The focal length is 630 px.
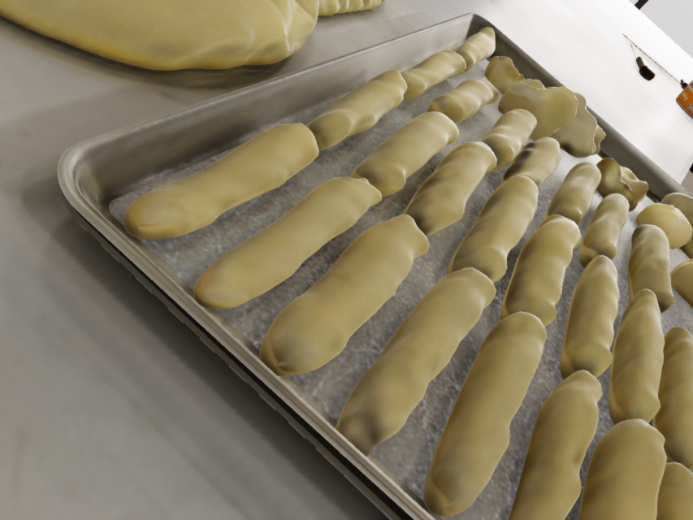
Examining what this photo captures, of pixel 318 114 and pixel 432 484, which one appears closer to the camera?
pixel 432 484

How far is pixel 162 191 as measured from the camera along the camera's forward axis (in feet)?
0.93

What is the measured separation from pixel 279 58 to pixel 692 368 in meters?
0.37

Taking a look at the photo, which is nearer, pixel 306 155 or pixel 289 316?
pixel 289 316

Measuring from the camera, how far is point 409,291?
37.6 cm

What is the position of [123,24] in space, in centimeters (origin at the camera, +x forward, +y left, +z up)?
(36.7, 13.1, 13.9)

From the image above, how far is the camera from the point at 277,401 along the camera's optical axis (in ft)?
0.86

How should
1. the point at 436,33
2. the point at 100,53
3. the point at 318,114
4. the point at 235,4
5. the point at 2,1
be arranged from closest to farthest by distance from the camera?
1. the point at 2,1
2. the point at 100,53
3. the point at 235,4
4. the point at 318,114
5. the point at 436,33

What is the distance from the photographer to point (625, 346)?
1.429ft

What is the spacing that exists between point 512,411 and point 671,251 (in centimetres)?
46.4

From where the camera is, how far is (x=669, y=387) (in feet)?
1.41

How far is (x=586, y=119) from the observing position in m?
0.69

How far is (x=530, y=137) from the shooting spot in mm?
672

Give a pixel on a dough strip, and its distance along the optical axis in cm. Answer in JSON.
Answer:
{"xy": [154, 221], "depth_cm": 27.1}

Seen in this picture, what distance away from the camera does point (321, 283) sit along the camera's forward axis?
30.6cm

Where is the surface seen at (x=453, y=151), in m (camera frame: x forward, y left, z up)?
(0.472, -0.080, 0.081)

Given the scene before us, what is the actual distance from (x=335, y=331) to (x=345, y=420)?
0.04 meters

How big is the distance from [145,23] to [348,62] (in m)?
0.17
